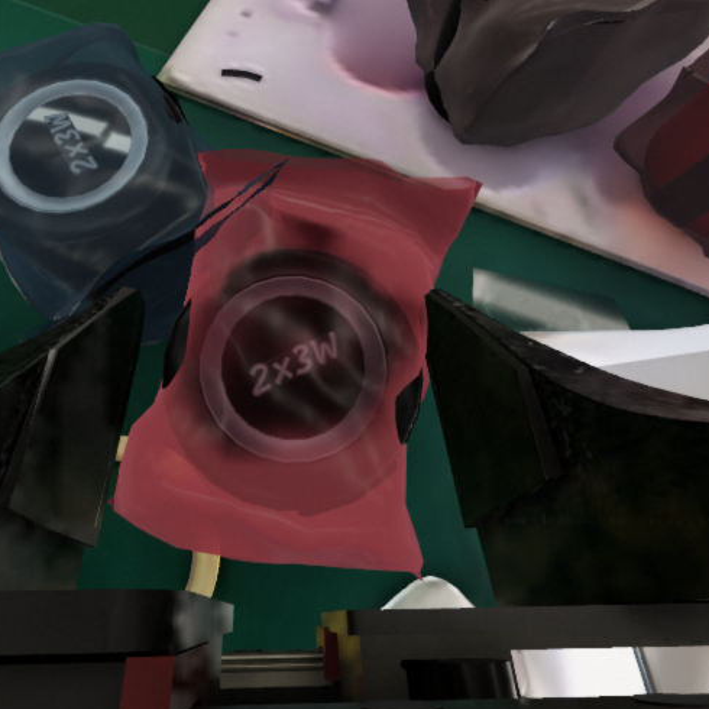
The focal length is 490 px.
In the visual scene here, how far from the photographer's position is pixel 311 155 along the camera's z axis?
267 millimetres

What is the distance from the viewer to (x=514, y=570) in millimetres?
117

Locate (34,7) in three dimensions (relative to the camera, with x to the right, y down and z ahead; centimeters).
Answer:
(-21.0, -22.8, 26.4)

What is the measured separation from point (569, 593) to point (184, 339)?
10.7 cm

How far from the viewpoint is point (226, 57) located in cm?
26.5

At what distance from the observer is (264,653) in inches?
4.09

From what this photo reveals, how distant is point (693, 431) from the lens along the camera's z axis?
0.211 feet

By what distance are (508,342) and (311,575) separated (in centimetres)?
16.4

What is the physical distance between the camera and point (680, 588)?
71 mm

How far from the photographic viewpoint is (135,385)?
0.234 meters

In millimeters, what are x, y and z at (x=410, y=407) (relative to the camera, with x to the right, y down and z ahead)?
(15, 13, 149)

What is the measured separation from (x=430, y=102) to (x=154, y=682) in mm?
297

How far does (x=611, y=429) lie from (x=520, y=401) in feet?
0.069

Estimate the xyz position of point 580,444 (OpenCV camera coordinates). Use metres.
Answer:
(0.035, 0.013, 0.086)

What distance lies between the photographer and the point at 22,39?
0.850 feet

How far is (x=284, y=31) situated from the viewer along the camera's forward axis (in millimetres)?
273

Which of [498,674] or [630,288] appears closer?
[498,674]

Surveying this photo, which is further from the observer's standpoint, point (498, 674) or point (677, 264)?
point (677, 264)

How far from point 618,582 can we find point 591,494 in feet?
0.038

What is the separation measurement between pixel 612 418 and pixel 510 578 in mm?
56
